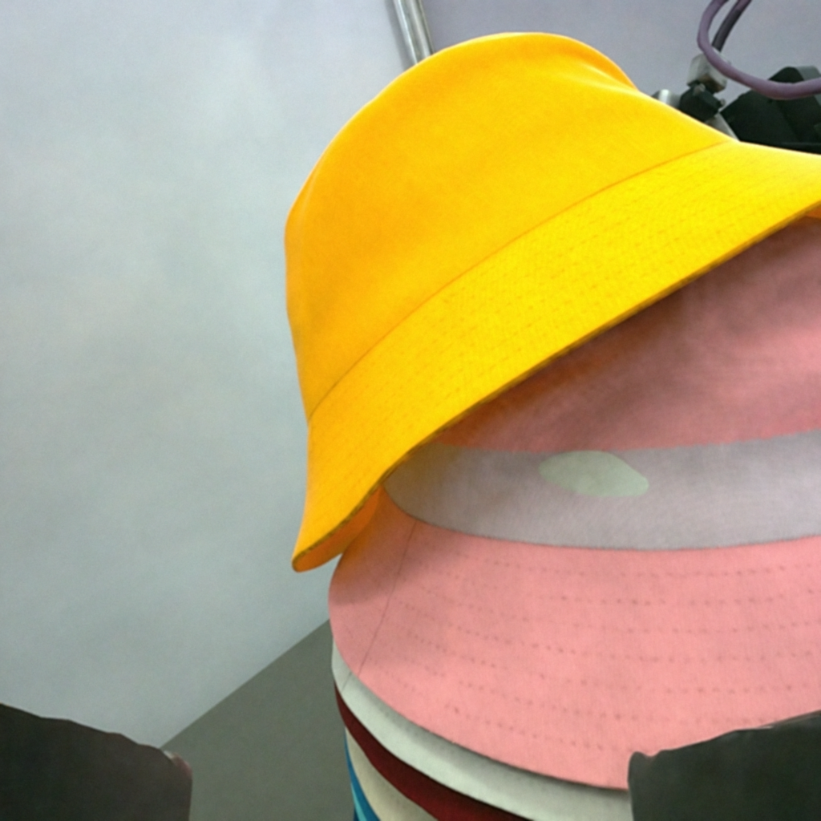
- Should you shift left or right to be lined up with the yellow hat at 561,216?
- right
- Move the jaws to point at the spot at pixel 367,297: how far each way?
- 1.2cm left and 6.3cm up
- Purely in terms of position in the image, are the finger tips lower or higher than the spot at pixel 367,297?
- lower
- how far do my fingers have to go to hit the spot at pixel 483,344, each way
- 1.7cm right, 5.3cm up and 6.3cm forward
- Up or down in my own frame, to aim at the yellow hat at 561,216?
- up
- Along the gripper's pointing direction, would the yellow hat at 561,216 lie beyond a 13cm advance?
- no
